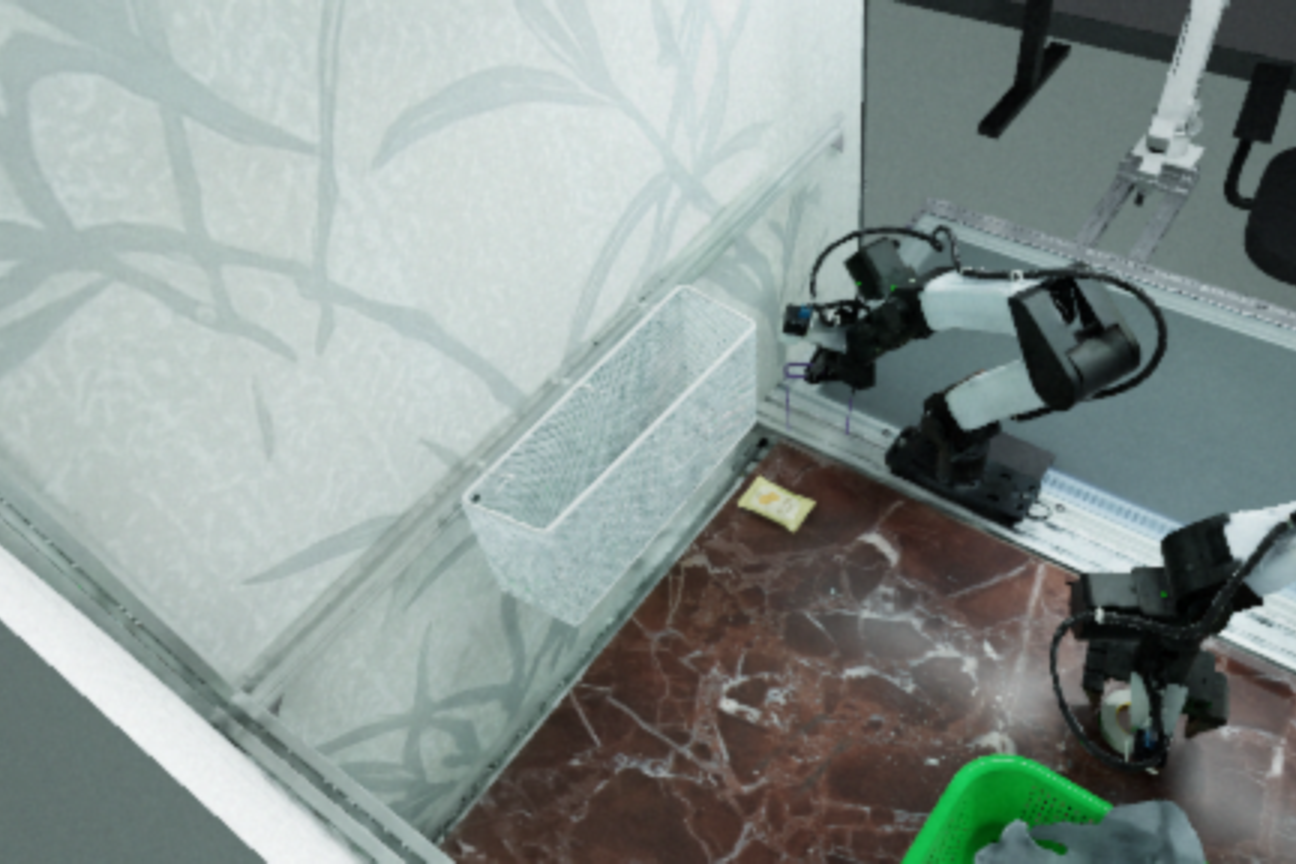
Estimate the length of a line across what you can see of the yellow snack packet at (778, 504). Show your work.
Real span ≈ 8.7 cm
Opposite edges: (747, 489), (803, 516)
Span in the image = √((803 - 747)² + (516 - 489)²) = 62 px
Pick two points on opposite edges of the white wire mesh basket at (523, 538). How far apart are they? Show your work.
Real span ≈ 38.1 cm
Opposite edges: (499, 584), (736, 312)
Span in the image = √((736 - 499)² + (584 - 312)²) = 361 px
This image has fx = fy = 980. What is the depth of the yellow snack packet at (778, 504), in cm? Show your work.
Depth = focal length · real span / span in the image = 980 · 8.7 / 62 = 137.5 cm
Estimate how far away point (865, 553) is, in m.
1.272
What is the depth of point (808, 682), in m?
1.160
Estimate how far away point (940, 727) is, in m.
1.111
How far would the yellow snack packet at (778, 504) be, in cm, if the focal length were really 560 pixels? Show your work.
Depth = focal length · real span / span in the image = 560 · 8.7 / 62 = 78.6 cm
